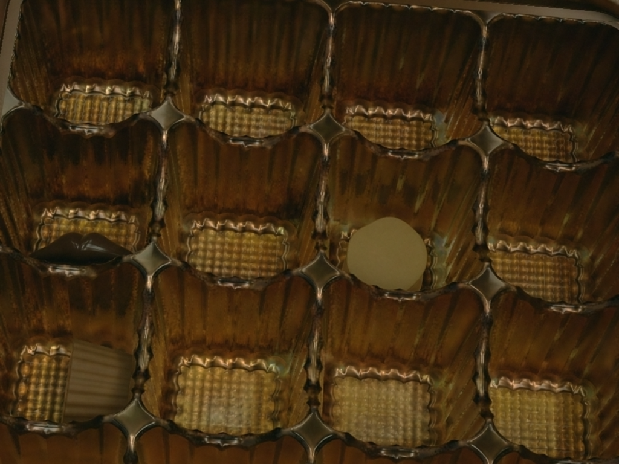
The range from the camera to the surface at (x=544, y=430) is forty-two centimetres.
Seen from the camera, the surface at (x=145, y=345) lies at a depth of thirty-eight centimetres.
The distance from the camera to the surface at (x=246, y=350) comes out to forty-two centimetres.
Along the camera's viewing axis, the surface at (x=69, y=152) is forty-two centimetres out.
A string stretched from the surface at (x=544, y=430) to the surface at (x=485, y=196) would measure seven centimetres.
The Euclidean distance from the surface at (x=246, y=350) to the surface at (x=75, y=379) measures five centimetres.
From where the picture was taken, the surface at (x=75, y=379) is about thirty-nine centimetres away.
